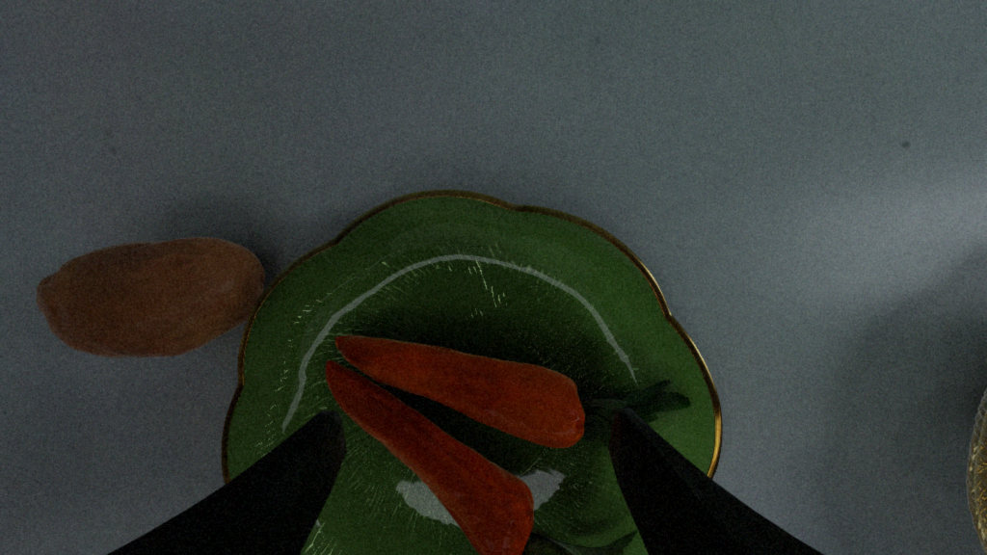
the spot at pixel (182,52) offset from fingertips = 19.2 cm to the left / 16.5 cm up / 13.8 cm forward
left/right shift for the spot at pixel (562,50) = 4.6 cm to the right
gripper line to the spot at pixel (562,50), vertical (wrist cam) = 16.1 cm up
the spot at pixel (919,369) side-to-side offset relative to the gripper = 24.8 cm to the right
the spot at pixel (919,369) offset from the fingertips along pointing direction = 5.9 cm
